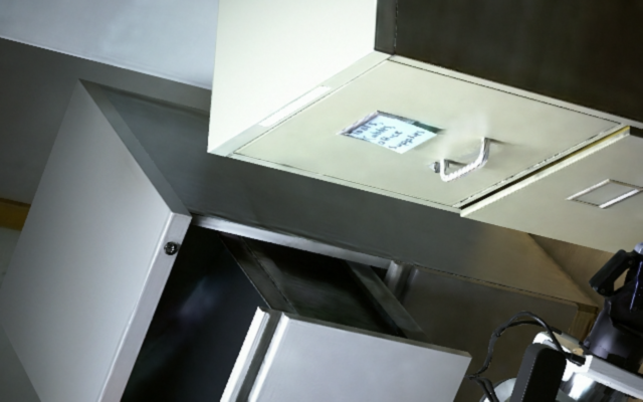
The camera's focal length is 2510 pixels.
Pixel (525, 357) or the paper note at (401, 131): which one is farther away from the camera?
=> The paper note at (401, 131)
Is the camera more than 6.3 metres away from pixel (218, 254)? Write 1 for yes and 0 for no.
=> 0
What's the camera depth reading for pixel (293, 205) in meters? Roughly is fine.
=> 3.4 metres
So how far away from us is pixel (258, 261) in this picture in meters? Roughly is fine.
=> 3.2 metres
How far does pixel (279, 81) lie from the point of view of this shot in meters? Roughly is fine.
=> 2.8 metres
